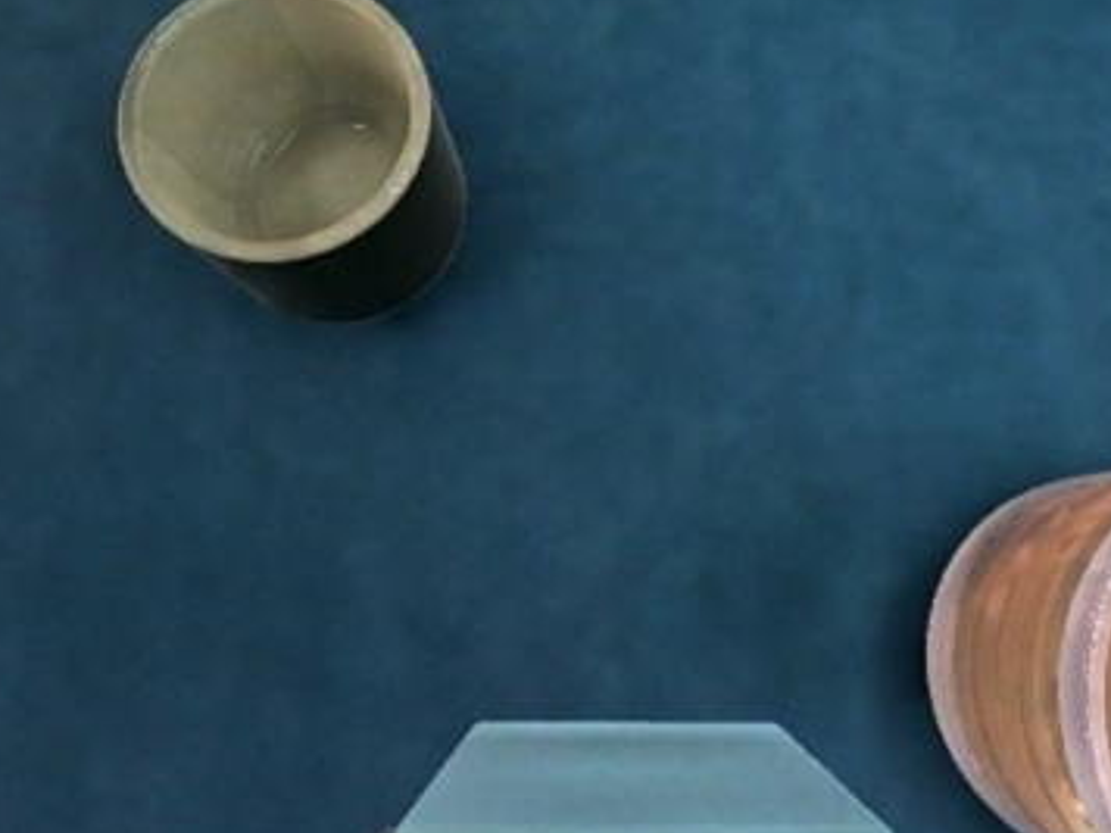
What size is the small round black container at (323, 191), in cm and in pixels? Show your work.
Actual size ≈ 5.6 cm
Opposite edges: (210, 261), (397, 25)
Size in pixels = √((397 − 210)² + (261 − 25)²) = 301 px
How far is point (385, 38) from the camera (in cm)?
12.1
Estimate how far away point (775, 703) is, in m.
0.142
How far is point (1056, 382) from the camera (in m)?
0.152
